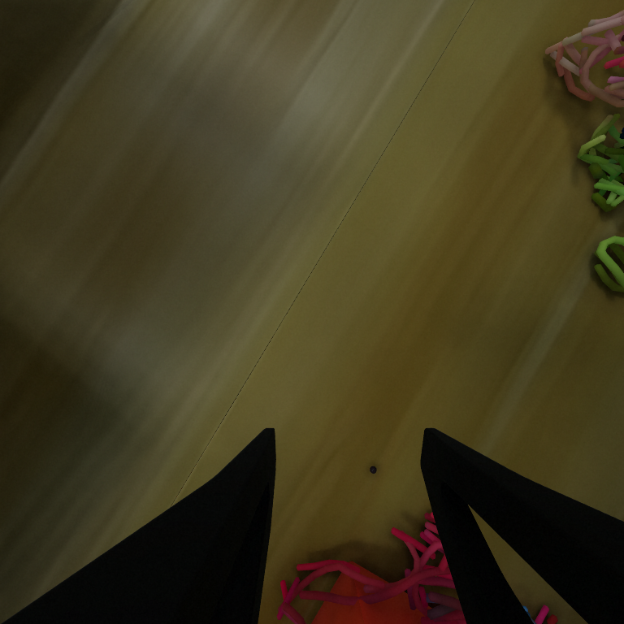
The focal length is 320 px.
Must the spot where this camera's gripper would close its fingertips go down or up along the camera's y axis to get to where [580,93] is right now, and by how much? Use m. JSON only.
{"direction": "up", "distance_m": 0.220}

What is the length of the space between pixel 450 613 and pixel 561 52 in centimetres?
43.9

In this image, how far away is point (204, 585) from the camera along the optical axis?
0.04 metres

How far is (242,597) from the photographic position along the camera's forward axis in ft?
0.22

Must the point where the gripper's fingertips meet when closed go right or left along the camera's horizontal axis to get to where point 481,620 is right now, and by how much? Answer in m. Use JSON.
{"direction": "right", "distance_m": 0.024}

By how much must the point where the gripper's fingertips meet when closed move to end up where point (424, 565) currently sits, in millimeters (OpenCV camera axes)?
(73, 150, 141)

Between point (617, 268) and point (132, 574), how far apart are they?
13.82 inches

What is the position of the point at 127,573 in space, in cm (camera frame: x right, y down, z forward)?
(-2.1, 3.0, 3.7)

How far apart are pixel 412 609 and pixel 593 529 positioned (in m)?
0.27

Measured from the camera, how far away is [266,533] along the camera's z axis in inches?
3.13

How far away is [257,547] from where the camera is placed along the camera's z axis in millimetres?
74

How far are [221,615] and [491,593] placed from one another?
5.7cm

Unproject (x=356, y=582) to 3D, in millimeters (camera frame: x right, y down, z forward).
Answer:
(33, 200, 234)

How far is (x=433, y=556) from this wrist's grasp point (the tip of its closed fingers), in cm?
22.3

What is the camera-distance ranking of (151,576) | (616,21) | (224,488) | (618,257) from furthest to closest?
1. (618,257)
2. (616,21)
3. (224,488)
4. (151,576)

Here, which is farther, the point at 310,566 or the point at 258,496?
the point at 310,566

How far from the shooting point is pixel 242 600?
0.07m

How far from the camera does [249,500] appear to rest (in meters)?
0.06

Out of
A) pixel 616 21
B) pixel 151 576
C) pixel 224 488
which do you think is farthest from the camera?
pixel 616 21

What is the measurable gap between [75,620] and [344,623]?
264 mm

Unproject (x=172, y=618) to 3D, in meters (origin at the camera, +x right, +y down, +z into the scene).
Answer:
(-0.014, 0.030, 0.031)

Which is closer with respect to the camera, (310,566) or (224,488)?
(224,488)

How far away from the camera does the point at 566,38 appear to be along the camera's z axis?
240mm

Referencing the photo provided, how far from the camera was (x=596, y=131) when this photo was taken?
0.26m

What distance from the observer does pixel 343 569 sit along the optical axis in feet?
0.76

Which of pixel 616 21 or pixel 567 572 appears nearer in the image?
pixel 567 572
